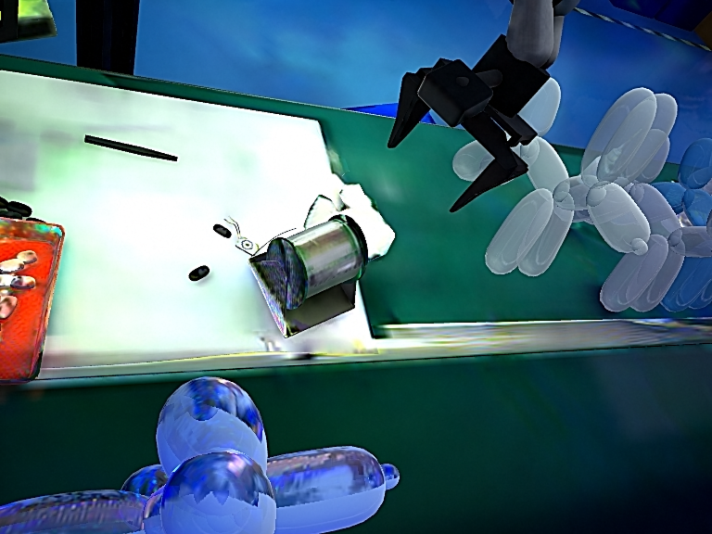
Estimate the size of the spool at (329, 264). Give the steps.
Physical span ≈ 11.3 cm
Endpoints: (263, 294), (367, 248)
Apparent span = √((367 − 263)² + (294 − 248)²) = 114 px
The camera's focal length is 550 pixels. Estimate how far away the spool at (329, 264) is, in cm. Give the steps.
Distance from the camera = focal length × physical span ÷ apparent span = 550 × 11.3 ÷ 114 = 54.5 cm
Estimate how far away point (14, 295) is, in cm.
45.6
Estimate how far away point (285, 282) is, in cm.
50.7
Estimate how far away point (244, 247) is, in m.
0.57
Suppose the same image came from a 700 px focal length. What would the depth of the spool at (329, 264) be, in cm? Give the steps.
Distance from the camera = focal length × physical span ÷ apparent span = 700 × 11.3 ÷ 114 = 69.4 cm
